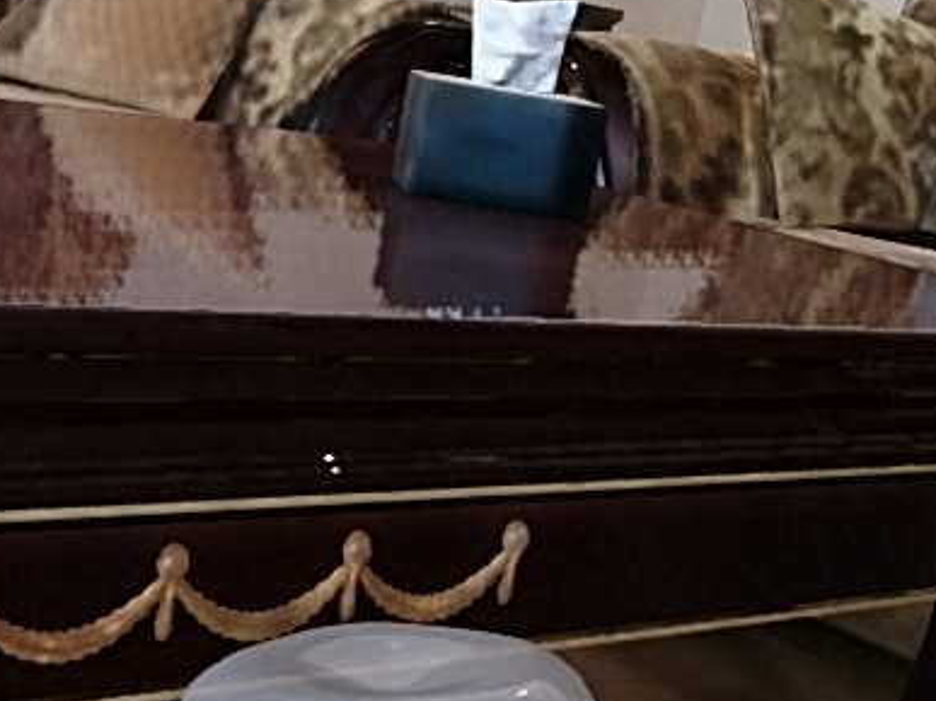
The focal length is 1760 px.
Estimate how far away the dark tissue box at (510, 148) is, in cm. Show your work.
Physical size ≈ 16.7 cm
Edges: (399, 130), (596, 163)
Size in the image = √((596 − 399)² + (163 − 130)²) = 200 px
Depth = focal length × physical size ÷ size in the image = 1760 × 16.7 ÷ 200 = 147.0 cm
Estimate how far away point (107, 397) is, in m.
0.758
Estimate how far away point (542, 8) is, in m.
1.384
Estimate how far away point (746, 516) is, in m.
1.086
